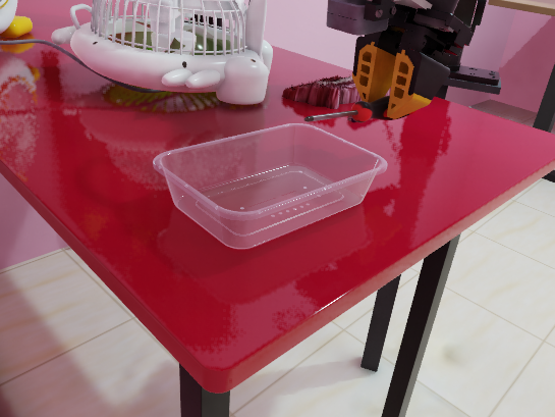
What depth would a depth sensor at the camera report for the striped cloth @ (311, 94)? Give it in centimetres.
66.4
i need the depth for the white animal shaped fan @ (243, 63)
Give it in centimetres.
61.2
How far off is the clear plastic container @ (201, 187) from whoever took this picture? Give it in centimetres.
43.1
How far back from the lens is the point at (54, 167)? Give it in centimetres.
45.0
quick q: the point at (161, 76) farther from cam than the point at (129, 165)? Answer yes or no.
yes
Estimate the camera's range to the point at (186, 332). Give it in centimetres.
28.4
